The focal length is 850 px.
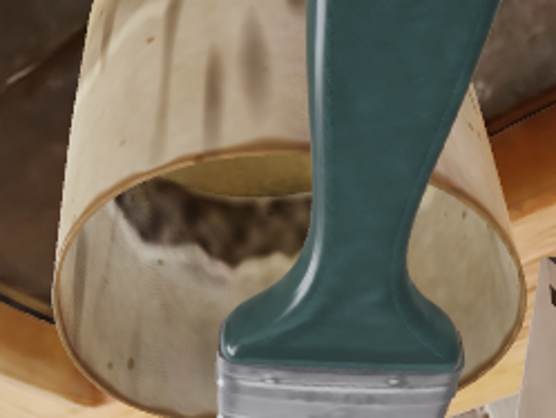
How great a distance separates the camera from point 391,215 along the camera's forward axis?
13.7 centimetres

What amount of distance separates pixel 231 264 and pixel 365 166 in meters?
0.119

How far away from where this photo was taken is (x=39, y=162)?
301 mm

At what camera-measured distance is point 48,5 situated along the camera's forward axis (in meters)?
0.253

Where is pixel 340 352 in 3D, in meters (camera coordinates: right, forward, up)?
(0.012, 0.164, -0.027)

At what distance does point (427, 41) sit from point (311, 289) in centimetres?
5.4

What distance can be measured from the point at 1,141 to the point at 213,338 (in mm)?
120

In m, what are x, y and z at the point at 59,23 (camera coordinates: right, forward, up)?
(-0.067, 0.258, 0.057)

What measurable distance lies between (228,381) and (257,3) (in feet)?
0.247

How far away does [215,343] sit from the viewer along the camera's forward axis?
22.4cm

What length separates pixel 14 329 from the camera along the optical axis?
0.337 m

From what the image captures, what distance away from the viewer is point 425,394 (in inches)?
6.81

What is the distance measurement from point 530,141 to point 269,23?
0.143 m

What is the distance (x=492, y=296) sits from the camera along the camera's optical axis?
197mm

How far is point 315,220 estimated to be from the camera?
14.1 centimetres

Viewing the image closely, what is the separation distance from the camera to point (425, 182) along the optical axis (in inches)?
5.23

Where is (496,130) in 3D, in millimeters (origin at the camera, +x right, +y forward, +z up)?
(74, 302, 27)
